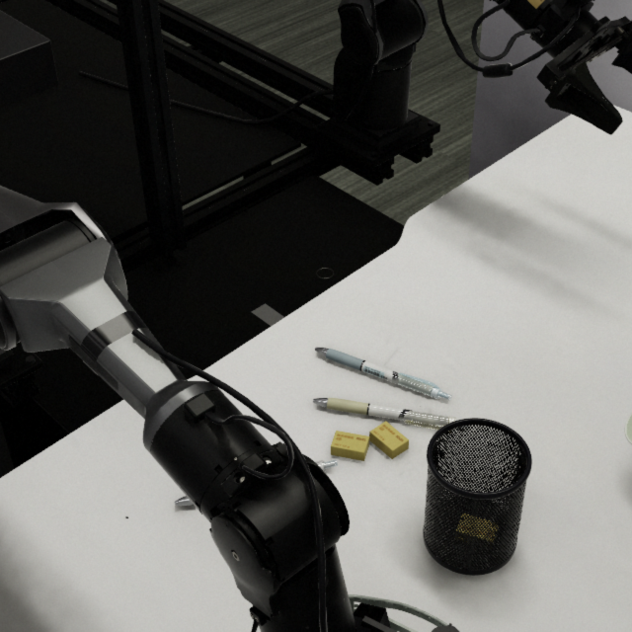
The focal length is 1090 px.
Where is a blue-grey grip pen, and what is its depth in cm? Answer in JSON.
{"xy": [374, 369], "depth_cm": 107.9}
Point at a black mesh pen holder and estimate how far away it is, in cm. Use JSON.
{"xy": [476, 506], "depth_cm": 84.5}
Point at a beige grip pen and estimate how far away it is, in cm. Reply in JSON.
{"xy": [423, 421], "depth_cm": 102.9}
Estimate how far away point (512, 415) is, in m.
1.042
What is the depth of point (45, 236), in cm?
73.4
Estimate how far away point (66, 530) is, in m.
0.945
